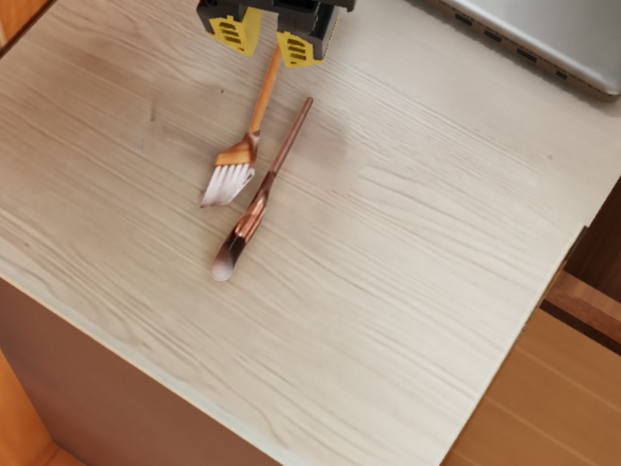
**Say the depth of the surface at 328,38.**
About 60.3 centimetres

**How far apart are the flat paintbrush seen at 244,157 and the surface at 328,38 in real space, point to point?**
About 9.7 centimetres

**Please verify whether the lens is less than 100 centimetres from the slim makeup brush seen at 230,254. Answer yes or no.**
Yes

**Give me the range from the camera to the surface at 561,20.**
About 69.6 centimetres

**How long would a straight line from the surface at 205,207 to the slim makeup brush seen at 230,254 be?**
About 4.0 centimetres

